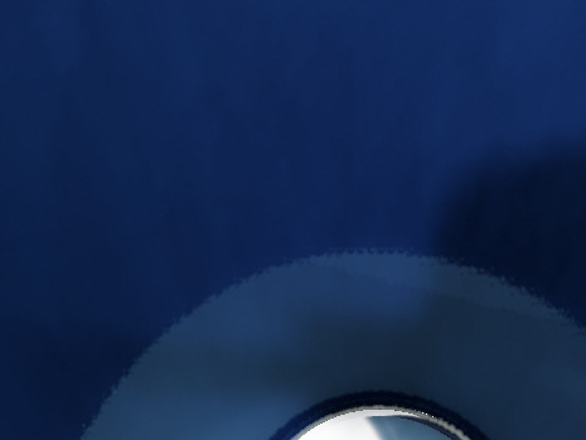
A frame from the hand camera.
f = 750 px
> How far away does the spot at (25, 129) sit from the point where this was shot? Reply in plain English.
The camera sees the spot at (25, 129) at a depth of 2.4 in.
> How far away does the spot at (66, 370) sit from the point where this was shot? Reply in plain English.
The camera sees the spot at (66, 370) at a depth of 2.9 in.
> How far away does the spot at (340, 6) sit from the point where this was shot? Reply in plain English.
The camera sees the spot at (340, 6) at a depth of 3.0 in.
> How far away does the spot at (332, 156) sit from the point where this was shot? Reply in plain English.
The camera sees the spot at (332, 156) at a depth of 3.6 in.
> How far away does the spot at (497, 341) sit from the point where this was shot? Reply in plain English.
The camera sees the spot at (497, 341) at a depth of 4.4 in.
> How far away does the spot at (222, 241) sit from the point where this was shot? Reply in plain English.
The camera sees the spot at (222, 241) at a depth of 3.6 in.
